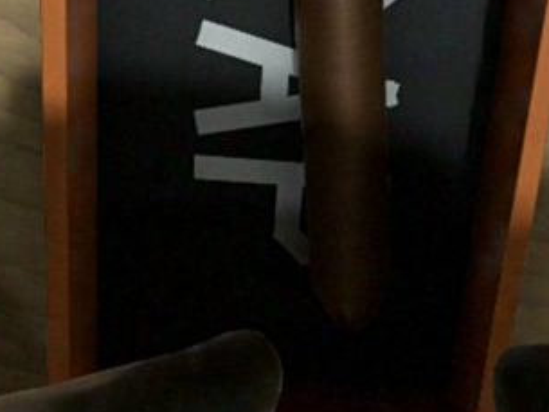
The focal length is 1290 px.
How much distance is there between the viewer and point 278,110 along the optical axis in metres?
0.187

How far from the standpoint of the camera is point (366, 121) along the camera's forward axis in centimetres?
17.6

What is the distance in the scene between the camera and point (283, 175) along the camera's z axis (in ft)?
0.629

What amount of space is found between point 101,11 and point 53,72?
0.026 meters

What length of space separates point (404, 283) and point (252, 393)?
72 mm

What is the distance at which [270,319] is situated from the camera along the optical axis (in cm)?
20.2

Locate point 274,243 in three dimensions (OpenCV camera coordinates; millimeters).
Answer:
(0, 6, 197)

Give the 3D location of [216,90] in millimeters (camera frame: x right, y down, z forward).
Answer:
(-8, -16, 186)

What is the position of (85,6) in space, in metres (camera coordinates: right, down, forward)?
(-0.024, -0.025, 0.170)

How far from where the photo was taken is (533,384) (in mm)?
123

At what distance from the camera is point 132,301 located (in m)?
0.201

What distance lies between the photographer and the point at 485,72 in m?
0.184

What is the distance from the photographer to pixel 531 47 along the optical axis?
160 mm

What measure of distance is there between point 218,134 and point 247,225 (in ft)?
0.050

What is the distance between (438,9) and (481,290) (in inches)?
1.58

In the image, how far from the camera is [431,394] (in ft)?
0.675
